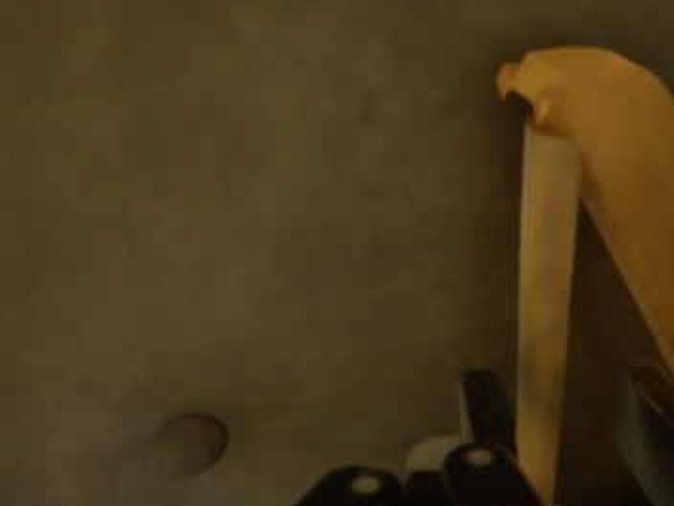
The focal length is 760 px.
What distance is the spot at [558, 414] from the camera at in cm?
17.2
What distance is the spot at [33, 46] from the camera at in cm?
14.4
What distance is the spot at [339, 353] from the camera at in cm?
17.3
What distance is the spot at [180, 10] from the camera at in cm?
13.4
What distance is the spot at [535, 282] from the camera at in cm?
14.7
